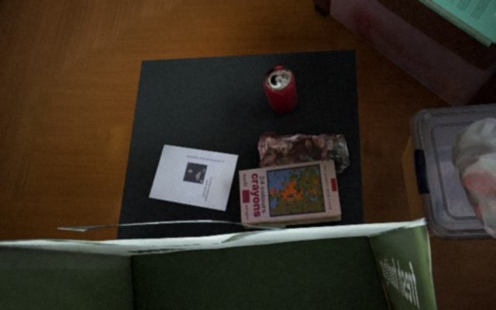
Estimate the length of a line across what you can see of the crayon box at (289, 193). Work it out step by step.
Physical span ≈ 20.2 cm
Edge pixels: (240, 199), (337, 189)
Apparent span = √((337 - 240)² + (199 - 189)²) = 98 px
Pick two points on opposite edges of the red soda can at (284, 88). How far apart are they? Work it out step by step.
Physical span ≈ 6.6 cm
Edge pixels: (265, 91), (295, 87)
Apparent span = √((295 - 265)² + (91 - 87)²) = 30 px
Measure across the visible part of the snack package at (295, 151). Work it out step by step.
Physical span ≈ 19.1 cm
Edge pixels: (258, 149), (348, 155)
Apparent span = √((348 - 258)² + (155 - 149)²) = 90 px
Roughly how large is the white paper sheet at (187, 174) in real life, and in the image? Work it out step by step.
Physical span ≈ 18.5 cm
Edge pixels: (156, 169), (231, 183)
Apparent span = √((231 - 156)² + (183 - 169)²) = 76 px
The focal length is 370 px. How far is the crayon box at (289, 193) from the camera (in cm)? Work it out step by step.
Distance = focal length × physical span / apparent span = 370 × 20.2 / 98 = 76.3 cm
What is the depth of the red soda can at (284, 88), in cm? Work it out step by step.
Distance = focal length × physical span / apparent span = 370 × 6.6 / 30 = 81.4 cm
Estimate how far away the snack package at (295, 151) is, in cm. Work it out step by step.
Distance = focal length × physical span / apparent span = 370 × 19.1 / 90 = 78.5 cm
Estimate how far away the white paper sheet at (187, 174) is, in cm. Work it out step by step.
Distance = focal length × physical span / apparent span = 370 × 18.5 / 76 = 90.1 cm
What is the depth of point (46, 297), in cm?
52.3
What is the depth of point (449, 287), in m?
1.13
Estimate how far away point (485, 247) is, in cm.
114.6
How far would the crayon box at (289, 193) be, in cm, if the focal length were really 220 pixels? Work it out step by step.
Distance = focal length × physical span / apparent span = 220 × 20.2 / 98 = 45.3 cm
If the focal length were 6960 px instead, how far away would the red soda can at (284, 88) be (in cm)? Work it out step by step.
Distance = focal length × physical span / apparent span = 6960 × 6.6 / 30 = 1531.2 cm
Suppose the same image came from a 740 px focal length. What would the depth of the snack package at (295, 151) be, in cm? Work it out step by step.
Distance = focal length × physical span / apparent span = 740 × 19.1 / 90 = 157.0 cm
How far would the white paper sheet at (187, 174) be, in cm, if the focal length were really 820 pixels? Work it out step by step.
Distance = focal length × physical span / apparent span = 820 × 18.5 / 76 = 199.6 cm
